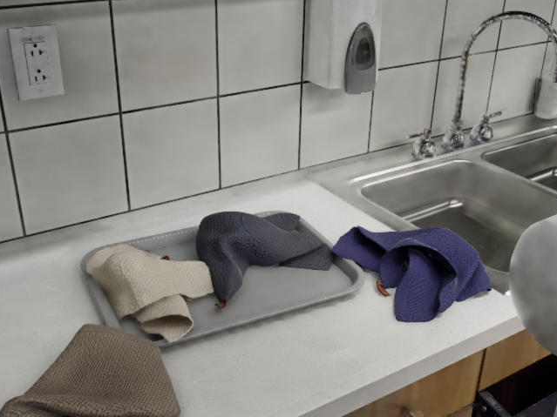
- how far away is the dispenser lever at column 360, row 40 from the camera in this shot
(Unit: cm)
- 130.7cm.
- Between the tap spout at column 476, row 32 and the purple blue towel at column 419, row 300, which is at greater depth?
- The tap spout.
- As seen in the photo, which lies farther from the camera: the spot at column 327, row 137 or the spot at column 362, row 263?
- The spot at column 327, row 137.
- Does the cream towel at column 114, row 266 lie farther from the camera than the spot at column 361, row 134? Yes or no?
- No.
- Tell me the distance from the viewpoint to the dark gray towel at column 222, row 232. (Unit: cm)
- 110.5cm.
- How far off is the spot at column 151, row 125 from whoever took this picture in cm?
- 124.4cm.
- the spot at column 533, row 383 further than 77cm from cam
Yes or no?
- Yes.
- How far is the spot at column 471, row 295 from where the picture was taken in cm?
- 104.2cm.
